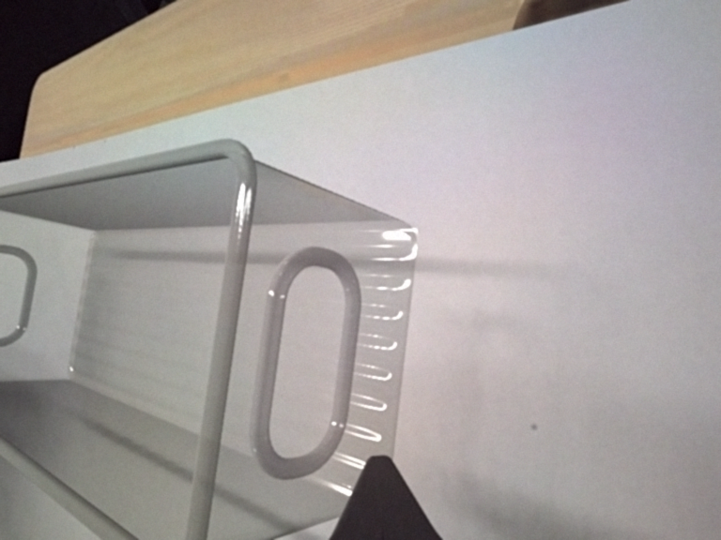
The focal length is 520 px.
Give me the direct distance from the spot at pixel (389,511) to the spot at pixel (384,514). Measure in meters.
0.001 metres
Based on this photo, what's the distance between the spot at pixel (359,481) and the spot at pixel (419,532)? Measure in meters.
0.021 metres
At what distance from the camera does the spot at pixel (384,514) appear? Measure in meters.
0.079 metres
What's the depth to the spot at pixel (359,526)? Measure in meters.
0.076 metres
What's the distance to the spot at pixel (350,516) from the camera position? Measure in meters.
0.079 metres
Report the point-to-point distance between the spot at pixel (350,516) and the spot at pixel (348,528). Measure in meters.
0.004 metres
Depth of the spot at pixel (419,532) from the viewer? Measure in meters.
0.073 metres
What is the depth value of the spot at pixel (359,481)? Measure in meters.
0.093 metres
